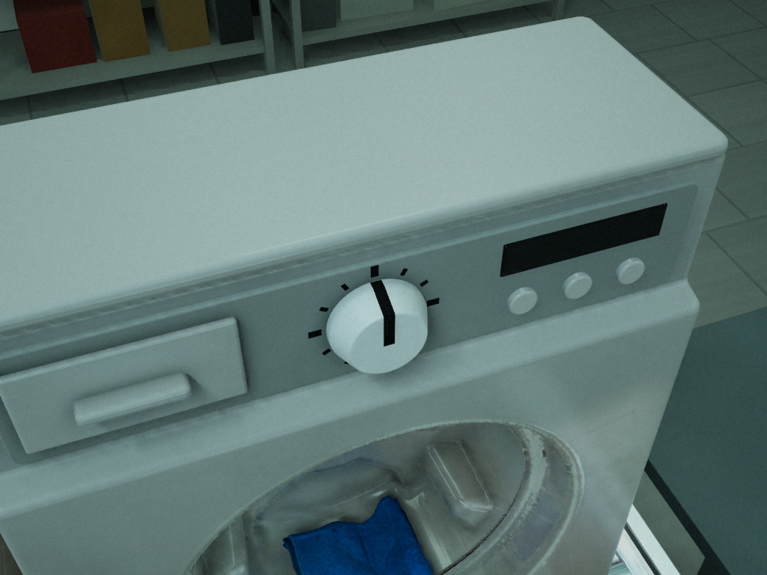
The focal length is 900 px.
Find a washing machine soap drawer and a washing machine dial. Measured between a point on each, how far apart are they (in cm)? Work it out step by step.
Washing machine soap drawer: at (87, 412), depth ≈ 38.2 cm
Washing machine dial: at (396, 334), depth ≈ 41.3 cm
Offset in the image plane ≈ 13.5 cm
Depth offset = 41.3 − 38.2 = 3.1 cm
Straight-line distance = √(offset in the image plane² + depth offset²) = √(13.5² + 3.1²) = 13.9 cm
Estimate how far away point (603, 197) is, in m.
0.43
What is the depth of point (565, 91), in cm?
47.2
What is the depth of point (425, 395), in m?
0.46
